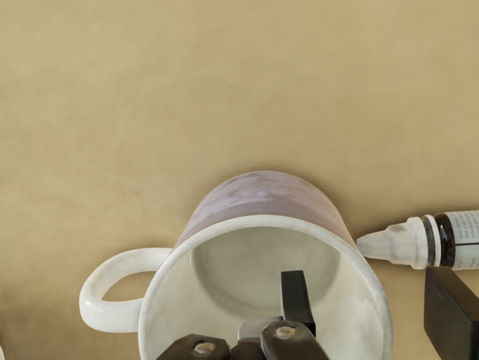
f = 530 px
Q: how far ahead along the gripper direction is point 423,82
(1) 8.5 cm
(2) 18.5 cm
(3) 88.1 cm
(4) 40.3 cm
A: (1) 8.5 cm
Q: Is point 180,163 right of the gripper or left of it?
(1) right
(2) left
A: (2) left
Q: How far is point 180,163 beyond where the jaws currently end, along the gripper axis?
(1) 36.8 cm
(2) 8.5 cm
(3) 17.7 cm
A: (2) 8.5 cm
Q: Tell me the sideways distance I'd have to cover to line up with point 56,269.
(1) 13.1 cm to the right
(2) 13.1 cm to the left
A: (2) 13.1 cm to the left
Q: Operator question: how far should I jog the arm left/right and up/down to center on point 423,82?
(1) 4.0 cm to the right, then 6.3 cm up
(2) 4.0 cm to the left, then 6.3 cm up
(3) 4.0 cm to the right, then 6.3 cm down
(4) 4.0 cm to the left, then 6.3 cm down
A: (1) 4.0 cm to the right, then 6.3 cm up
Q: Along the hand's up/down axis, how far is point 180,163 from the gripper's pointing line?
(1) 2.6 cm down
(2) 2.6 cm up
A: (2) 2.6 cm up
